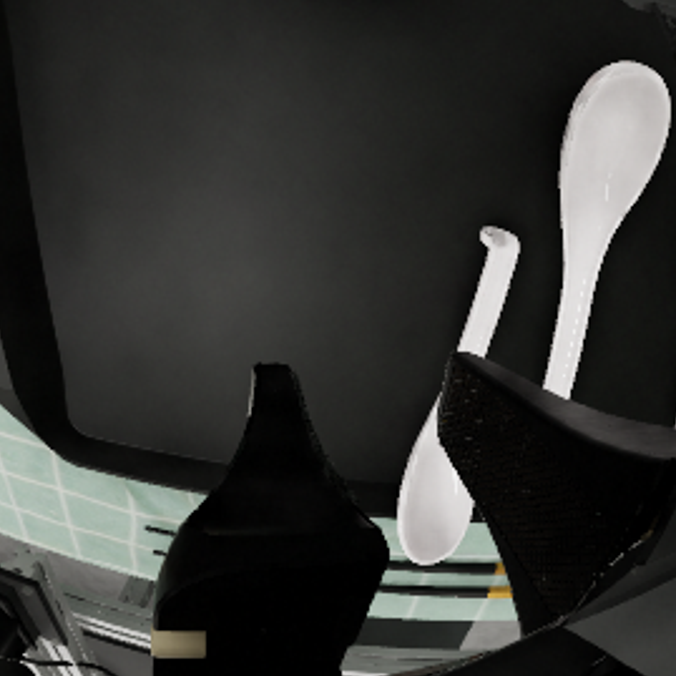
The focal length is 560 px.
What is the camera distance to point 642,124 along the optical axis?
0.552ft

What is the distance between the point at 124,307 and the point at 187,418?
66 millimetres

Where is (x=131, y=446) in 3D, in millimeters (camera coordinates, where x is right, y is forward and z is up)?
(-108, 287, -62)

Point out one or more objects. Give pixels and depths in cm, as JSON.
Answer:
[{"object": "white spoon", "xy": [611, 104], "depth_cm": 16.7}]

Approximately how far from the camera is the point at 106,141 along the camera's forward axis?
20.0 centimetres

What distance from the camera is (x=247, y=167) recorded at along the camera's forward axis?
7.98 inches

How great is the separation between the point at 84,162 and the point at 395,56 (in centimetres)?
13.4

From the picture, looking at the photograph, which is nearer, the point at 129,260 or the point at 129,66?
the point at 129,66

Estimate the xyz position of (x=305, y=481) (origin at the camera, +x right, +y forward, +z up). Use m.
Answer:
(-0.004, 0.077, -0.020)

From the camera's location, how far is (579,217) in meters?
0.201

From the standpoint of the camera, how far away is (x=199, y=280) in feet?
0.754

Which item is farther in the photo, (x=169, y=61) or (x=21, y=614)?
(x=21, y=614)

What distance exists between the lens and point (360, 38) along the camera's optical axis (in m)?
0.176

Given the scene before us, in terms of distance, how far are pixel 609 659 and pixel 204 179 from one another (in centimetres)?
20.4

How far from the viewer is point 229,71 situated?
184 mm

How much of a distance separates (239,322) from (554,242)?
0.444 feet

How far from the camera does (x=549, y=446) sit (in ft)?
0.336

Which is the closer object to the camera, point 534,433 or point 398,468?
point 534,433
